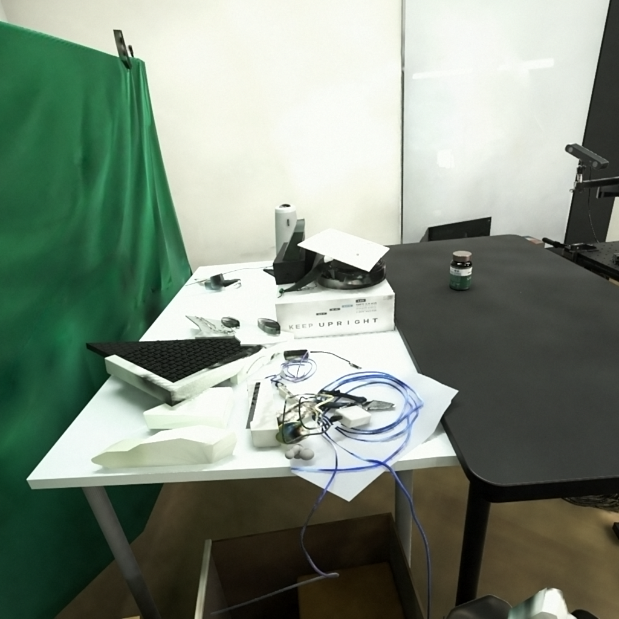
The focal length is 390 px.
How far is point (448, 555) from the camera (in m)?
1.237
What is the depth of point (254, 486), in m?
1.539
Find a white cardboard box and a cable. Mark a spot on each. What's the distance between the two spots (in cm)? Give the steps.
White cardboard box: pixel (298, 316), depth ≈ 109.7 cm
Cable: pixel (276, 385), depth ≈ 91.6 cm
Gap in the image plane ≈ 16.4 cm
Depth gap = 109.7 − 91.6 = 18.1 cm
Straight-line distance = √(gap in the image plane² + depth gap²) = √(16.4² + 18.1²) = 24.4 cm
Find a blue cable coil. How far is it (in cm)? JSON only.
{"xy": [392, 425], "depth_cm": 77.0}
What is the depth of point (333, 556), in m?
0.892
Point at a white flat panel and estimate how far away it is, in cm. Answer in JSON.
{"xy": [369, 252], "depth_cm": 119.3}
